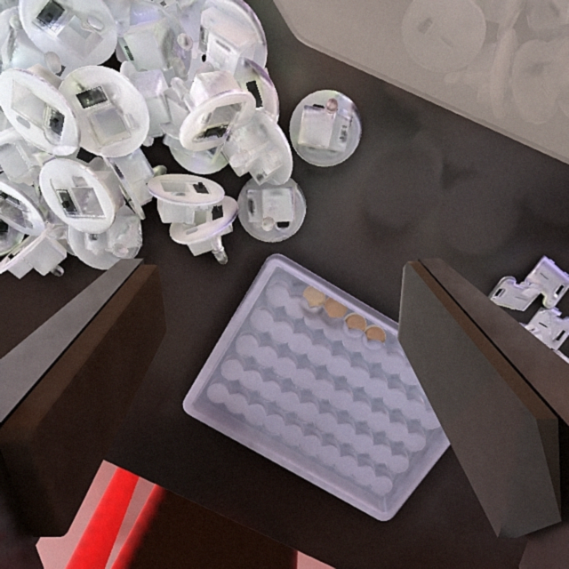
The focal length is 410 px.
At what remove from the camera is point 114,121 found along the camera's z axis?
0.173 meters

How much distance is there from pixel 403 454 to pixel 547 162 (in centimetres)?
16.0

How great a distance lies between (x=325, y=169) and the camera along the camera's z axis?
7.70 inches

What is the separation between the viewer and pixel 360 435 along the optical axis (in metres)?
0.216

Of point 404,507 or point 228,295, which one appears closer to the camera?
point 228,295

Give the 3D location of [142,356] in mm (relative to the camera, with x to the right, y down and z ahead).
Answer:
(-23, 12, 66)

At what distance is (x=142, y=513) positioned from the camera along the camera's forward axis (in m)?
0.374

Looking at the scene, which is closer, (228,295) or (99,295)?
(99,295)

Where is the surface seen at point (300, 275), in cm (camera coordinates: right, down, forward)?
(0.7, -0.4, 19.5)

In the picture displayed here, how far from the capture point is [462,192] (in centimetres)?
19.5

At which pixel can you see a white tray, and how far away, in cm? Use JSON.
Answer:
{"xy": [308, 426], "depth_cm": 22.3}

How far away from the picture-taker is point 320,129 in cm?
17.8

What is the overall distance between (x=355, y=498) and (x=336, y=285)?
0.115 m

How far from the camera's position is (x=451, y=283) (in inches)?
2.58

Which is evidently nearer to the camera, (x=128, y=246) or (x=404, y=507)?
(x=128, y=246)

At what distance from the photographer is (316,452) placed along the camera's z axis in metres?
0.219

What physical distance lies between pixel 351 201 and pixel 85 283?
143 millimetres

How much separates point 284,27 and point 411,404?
0.623 feet
